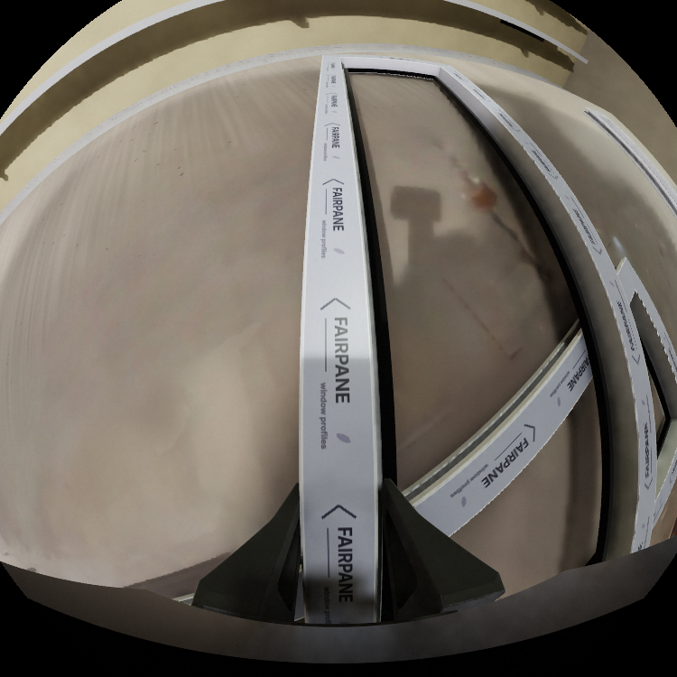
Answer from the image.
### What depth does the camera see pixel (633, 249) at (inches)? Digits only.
9.6

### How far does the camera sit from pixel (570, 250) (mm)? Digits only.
176

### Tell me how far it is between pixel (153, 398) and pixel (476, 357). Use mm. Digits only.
246

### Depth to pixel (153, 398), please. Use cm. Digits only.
17.6

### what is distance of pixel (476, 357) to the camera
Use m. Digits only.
0.189

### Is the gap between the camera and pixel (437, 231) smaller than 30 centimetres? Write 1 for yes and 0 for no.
1

